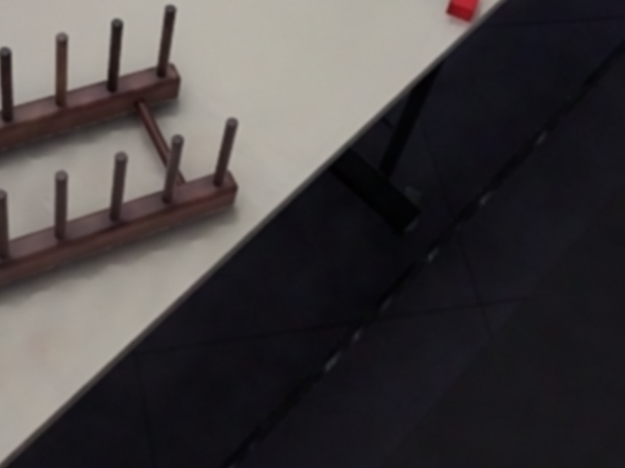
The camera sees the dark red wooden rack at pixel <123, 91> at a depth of 0.9 meters.
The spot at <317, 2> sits 1.0 meters from the camera.
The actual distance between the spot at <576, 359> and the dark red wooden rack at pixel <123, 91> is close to 1.1 meters.
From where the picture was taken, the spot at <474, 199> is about 1.8 meters away.
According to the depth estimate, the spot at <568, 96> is 2.0 meters from the camera.
